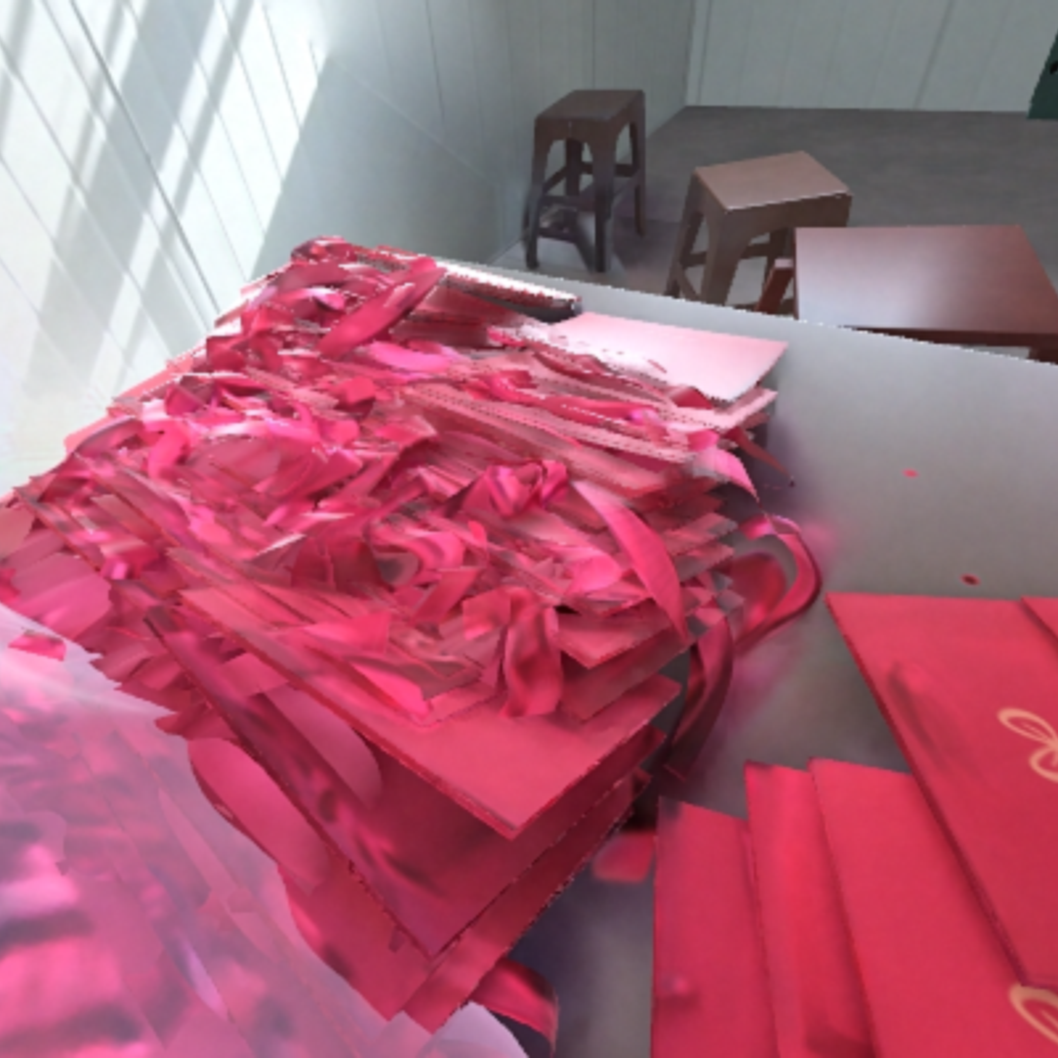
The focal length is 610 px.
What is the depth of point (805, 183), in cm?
130.7
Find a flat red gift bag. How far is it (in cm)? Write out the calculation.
Position in the image: (792, 839)
Edges: (759, 917), (838, 903)
Size in pixels = sqrt((838 - 759)^2 + (917 - 903)^2) = 80 px
Real size: about 2.4 cm
Distance from the camera = focal length * real size / size in pixels = 610 * 2.4 / 80 = 18.3 cm
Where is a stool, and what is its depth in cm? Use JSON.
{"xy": [599, 125], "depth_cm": 181.6}
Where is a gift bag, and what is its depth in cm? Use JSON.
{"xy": [702, 1014], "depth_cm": 15.8}
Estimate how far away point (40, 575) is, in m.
0.281
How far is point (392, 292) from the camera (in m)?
0.359
